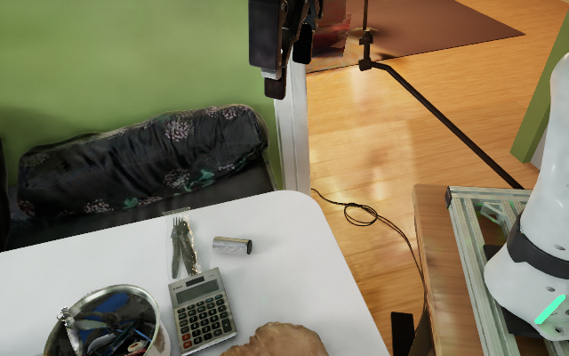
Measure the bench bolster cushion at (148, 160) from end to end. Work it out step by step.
Physical size ~ 85.0 cm
Edge pixels: (16, 195), (268, 130)
Size in pixels = sqrt((268 - 16)**2 + (195 - 130)**2) = 260 px
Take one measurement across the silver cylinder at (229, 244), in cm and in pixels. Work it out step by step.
Physical size ~ 8.5 cm
Edge pixels: (212, 243), (251, 247)
Size in pixels = sqrt((251 - 212)**2 + (247 - 243)**2) = 39 px
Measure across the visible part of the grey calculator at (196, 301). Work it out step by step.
Physical size ~ 14.2 cm
Edge pixels: (189, 276), (210, 346)
Size in pixels = sqrt((210 - 189)**2 + (346 - 276)**2) = 73 px
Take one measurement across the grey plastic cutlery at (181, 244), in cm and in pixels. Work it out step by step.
Physical size ~ 6.9 cm
Edge pixels: (166, 247), (197, 241)
Size in pixels = sqrt((197 - 166)**2 + (247 - 241)**2) = 32 px
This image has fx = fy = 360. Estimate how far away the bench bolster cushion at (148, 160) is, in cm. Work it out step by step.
Distance = focal length * physical size / size in pixels = 360 * 85.0 / 260 = 117.7 cm
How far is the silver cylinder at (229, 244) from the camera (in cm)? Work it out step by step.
Distance = focal length * physical size / size in pixels = 360 * 8.5 / 39 = 78.5 cm
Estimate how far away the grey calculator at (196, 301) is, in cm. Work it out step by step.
Distance = focal length * physical size / size in pixels = 360 * 14.2 / 73 = 70.0 cm
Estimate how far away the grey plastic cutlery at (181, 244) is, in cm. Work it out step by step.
Distance = focal length * physical size / size in pixels = 360 * 6.9 / 32 = 77.6 cm
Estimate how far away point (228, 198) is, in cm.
123.9
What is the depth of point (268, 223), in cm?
85.2
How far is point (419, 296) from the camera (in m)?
1.476
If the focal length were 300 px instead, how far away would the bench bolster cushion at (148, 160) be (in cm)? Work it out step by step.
Distance = focal length * physical size / size in pixels = 300 * 85.0 / 260 = 98.1 cm
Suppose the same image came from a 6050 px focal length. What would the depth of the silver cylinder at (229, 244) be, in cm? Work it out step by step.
Distance = focal length * physical size / size in pixels = 6050 * 8.5 / 39 = 1318.6 cm
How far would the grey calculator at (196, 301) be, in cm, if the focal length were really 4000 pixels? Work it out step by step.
Distance = focal length * physical size / size in pixels = 4000 * 14.2 / 73 = 778.1 cm
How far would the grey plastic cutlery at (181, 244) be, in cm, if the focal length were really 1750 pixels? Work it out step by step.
Distance = focal length * physical size / size in pixels = 1750 * 6.9 / 32 = 377.3 cm
